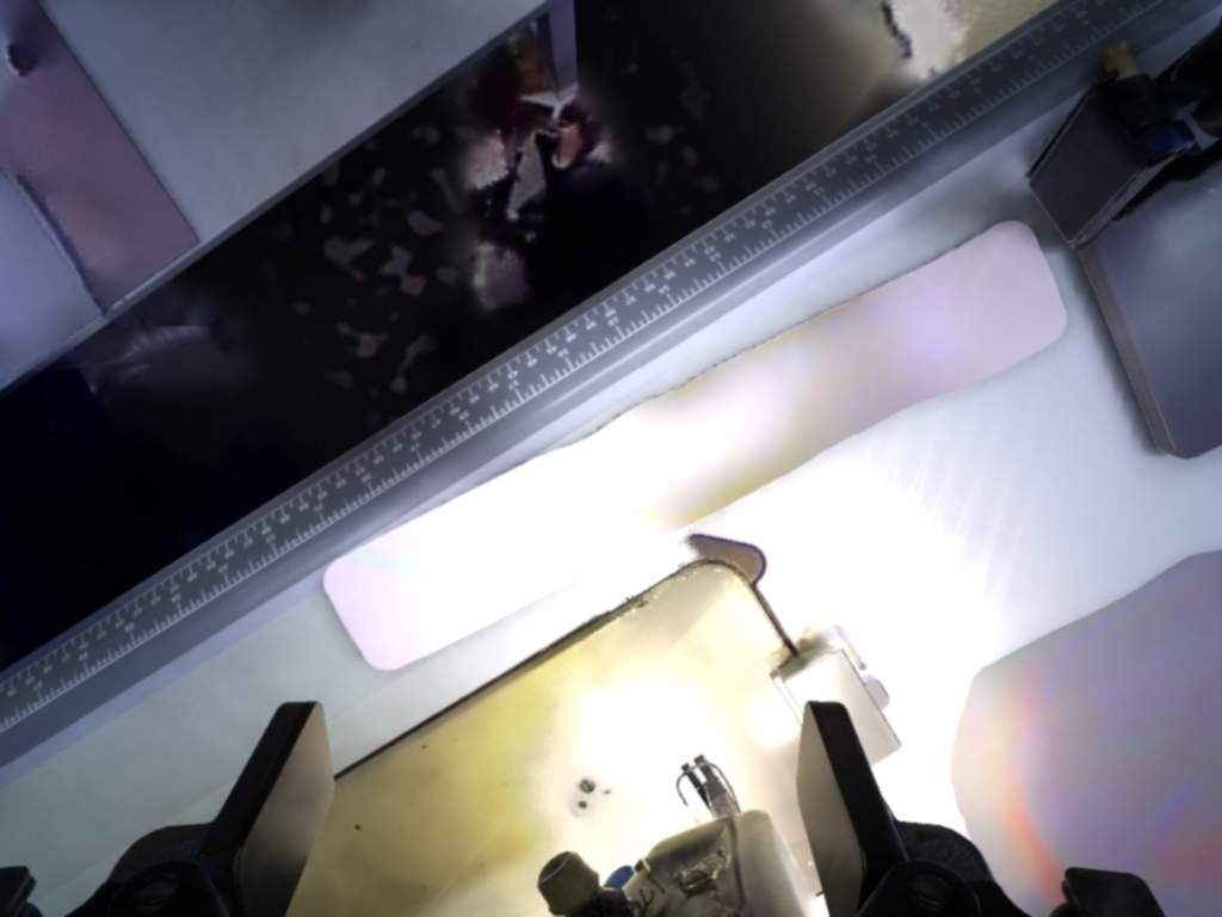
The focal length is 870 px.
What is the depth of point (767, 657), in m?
0.393
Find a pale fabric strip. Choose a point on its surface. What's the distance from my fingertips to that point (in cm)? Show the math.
Where the fingertips would meet: pixel (567, 697), depth ≈ 16.9 cm
Pale fabric strip: pixel (388, 602), depth ≈ 38.1 cm
Forward = object depth − fingertip depth = 38.1 − 16.9 = 21.2 cm
Right of the fingertips ≈ -8.9 cm
Down from the fingertips ≈ 1.7 cm
Distance = √(forward² + right² + down²) = √(21.2² + (-8.9)² + 1.7²) = 23.1 cm
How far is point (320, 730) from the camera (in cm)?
15.2
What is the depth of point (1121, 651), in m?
0.388
